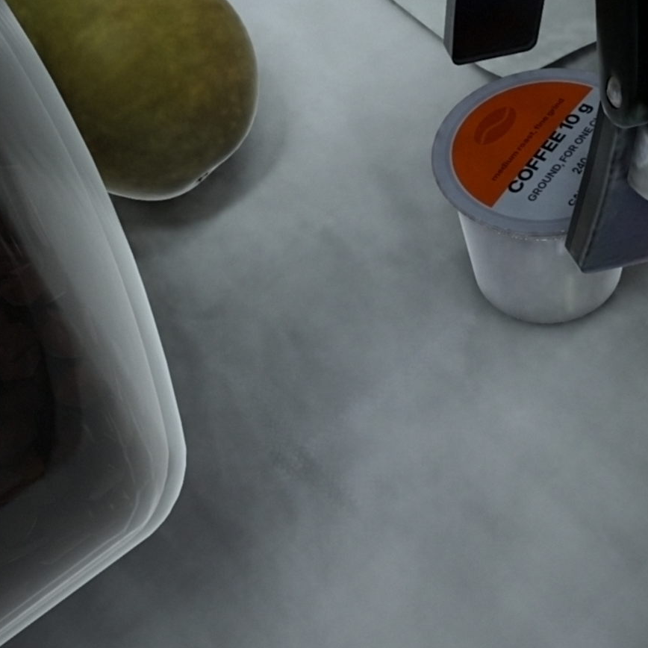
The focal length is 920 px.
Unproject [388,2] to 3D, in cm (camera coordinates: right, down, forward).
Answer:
(2.2, -11.1, 31.7)

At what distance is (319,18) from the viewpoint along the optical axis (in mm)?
320

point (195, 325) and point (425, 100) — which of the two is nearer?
point (195, 325)

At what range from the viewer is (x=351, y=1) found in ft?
1.05

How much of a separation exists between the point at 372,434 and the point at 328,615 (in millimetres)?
45

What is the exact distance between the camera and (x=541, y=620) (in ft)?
0.64

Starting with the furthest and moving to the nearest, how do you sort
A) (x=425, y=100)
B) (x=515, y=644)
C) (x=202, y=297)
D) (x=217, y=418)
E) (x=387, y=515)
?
(x=425, y=100) > (x=202, y=297) > (x=217, y=418) > (x=387, y=515) > (x=515, y=644)

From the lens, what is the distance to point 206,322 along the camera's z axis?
25.7 cm

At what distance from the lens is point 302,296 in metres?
0.26

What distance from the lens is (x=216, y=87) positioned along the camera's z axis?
9.78 inches

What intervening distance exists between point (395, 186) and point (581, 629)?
13.3 centimetres

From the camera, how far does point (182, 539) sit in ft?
0.73

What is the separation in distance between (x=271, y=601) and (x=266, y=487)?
28 millimetres

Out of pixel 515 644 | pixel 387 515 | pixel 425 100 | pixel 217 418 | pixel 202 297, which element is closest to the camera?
pixel 515 644

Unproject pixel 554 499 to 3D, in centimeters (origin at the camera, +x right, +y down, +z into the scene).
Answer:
(5.2, 3.9, 20.9)

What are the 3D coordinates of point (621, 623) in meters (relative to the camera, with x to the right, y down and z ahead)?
(0.061, 0.061, 0.192)

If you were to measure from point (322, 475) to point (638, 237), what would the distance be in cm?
9.4

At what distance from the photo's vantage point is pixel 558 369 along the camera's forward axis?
22.7 cm

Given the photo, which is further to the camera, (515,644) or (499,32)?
(499,32)

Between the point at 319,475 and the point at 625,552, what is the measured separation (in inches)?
2.79

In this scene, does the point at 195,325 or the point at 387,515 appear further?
the point at 195,325

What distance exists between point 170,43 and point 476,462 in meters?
0.13

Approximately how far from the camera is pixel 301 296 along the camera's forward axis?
0.836 ft
